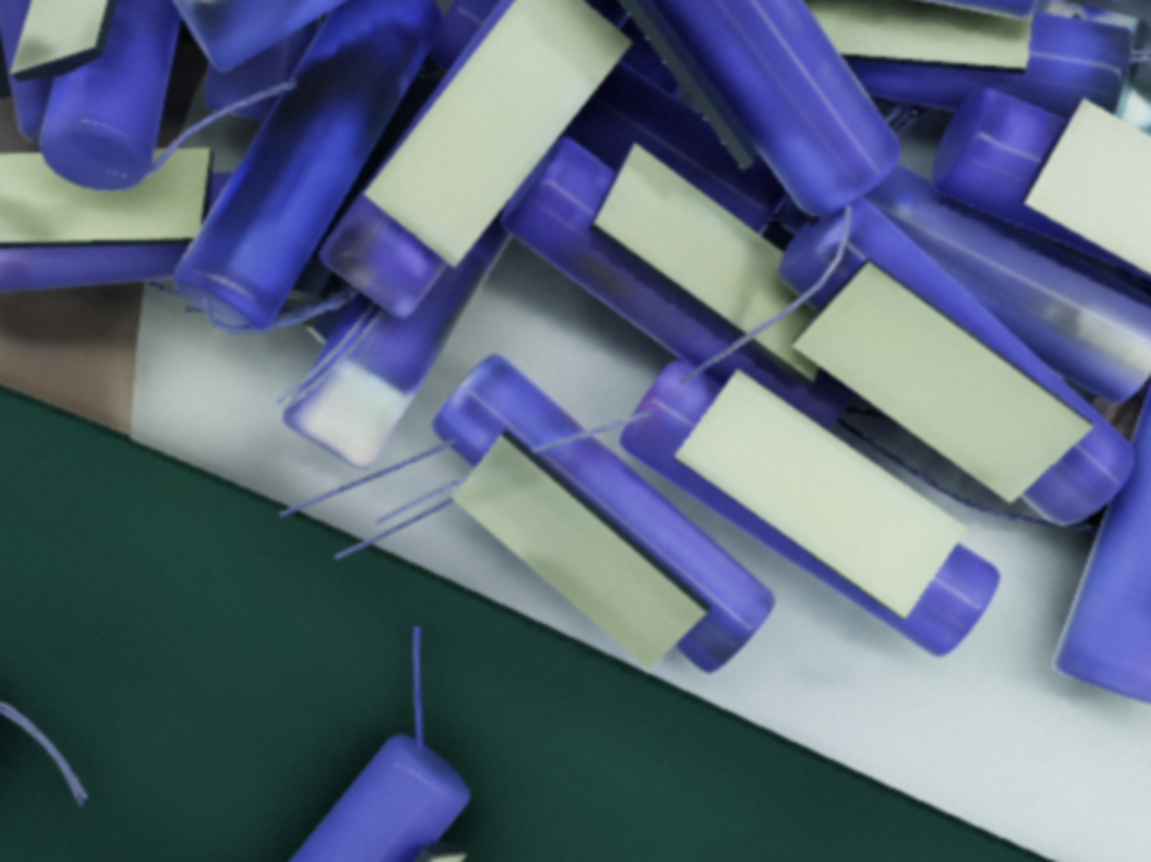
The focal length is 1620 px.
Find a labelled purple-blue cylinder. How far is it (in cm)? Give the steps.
Location: (924, 365)
Endpoints: (908, 429), (1004, 325)
Apparent span = √((1004 - 908)² + (429 - 325)²) = 142 px
True span ≈ 2.3 cm
Distance from the camera = focal length · true span / apparent span = 1620 · 2.3 / 142 = 26.2 cm
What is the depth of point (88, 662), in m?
0.312
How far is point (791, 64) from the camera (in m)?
0.244
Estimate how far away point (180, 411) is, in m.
0.304
